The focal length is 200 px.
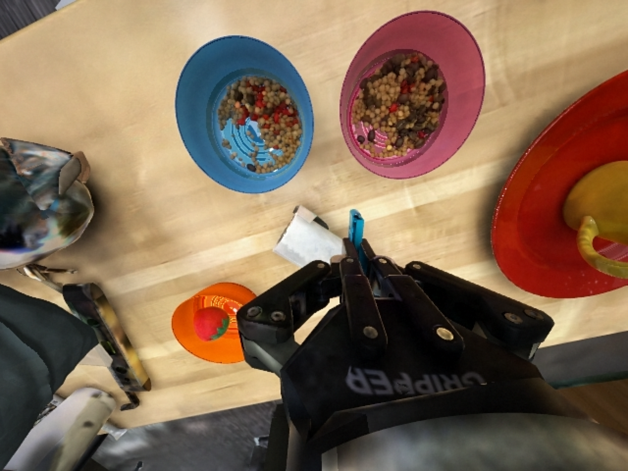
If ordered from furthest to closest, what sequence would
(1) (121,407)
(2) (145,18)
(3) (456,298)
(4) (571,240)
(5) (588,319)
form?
1. (1) (121,407)
2. (5) (588,319)
3. (4) (571,240)
4. (2) (145,18)
5. (3) (456,298)

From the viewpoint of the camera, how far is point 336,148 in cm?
22.3

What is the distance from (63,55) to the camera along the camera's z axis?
19.5cm

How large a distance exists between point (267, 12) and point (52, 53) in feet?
0.704

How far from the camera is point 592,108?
18.9 centimetres

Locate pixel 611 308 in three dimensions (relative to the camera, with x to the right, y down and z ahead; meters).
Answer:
(0.453, 0.111, 0.302)

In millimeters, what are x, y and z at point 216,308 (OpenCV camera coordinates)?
(-140, 105, 286)

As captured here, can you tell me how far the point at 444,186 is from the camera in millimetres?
238

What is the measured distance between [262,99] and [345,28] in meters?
0.100

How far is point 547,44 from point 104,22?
41.7 cm

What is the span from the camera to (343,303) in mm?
92

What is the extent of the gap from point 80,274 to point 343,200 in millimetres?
388

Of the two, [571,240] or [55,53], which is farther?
[571,240]

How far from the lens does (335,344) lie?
0.071 metres

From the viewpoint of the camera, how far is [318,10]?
181 mm

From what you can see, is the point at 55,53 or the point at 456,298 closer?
the point at 456,298

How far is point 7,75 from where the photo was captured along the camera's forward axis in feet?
0.659

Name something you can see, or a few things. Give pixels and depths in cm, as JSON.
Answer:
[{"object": "pink bowl", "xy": [461, 103], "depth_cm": 18.2}, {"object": "mixed beans", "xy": [392, 117], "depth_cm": 20.3}, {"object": "blue bowl", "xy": [192, 117], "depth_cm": 18.6}]
